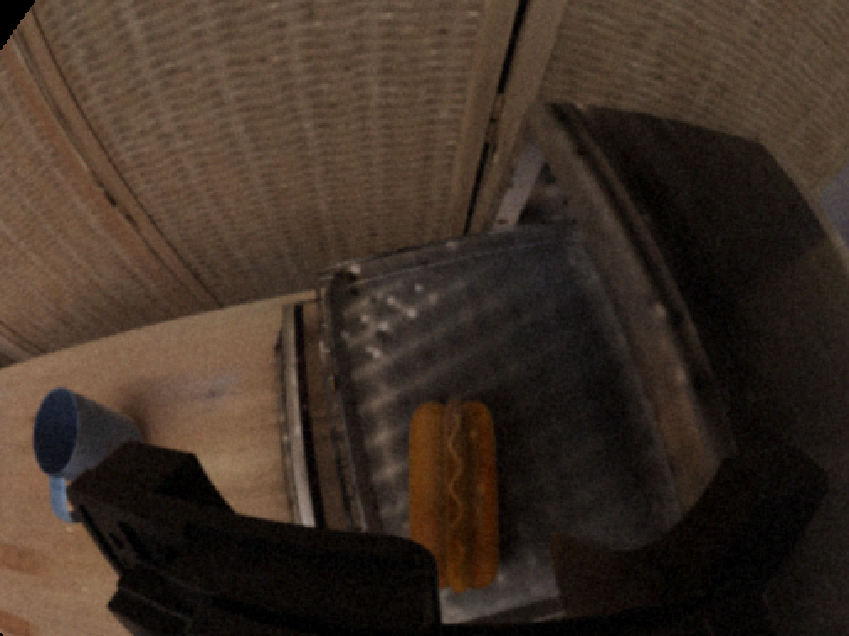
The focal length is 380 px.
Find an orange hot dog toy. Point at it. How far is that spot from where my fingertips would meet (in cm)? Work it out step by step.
Where the fingertips would meet: at (463, 542), depth ≈ 14.2 cm
Orange hot dog toy: at (448, 515), depth ≈ 17.4 cm
Forward = object depth - fingertip depth = 17.4 - 14.2 = 3.2 cm
Right of the fingertips ≈ -0.8 cm
Down from the fingertips ≈ 0.3 cm
Distance = √(forward² + right² + down²) = √(3.2² + (-0.8)² + 0.3²) = 3.3 cm
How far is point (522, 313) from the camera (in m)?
0.250
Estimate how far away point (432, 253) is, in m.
0.260
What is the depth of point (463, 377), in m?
0.233
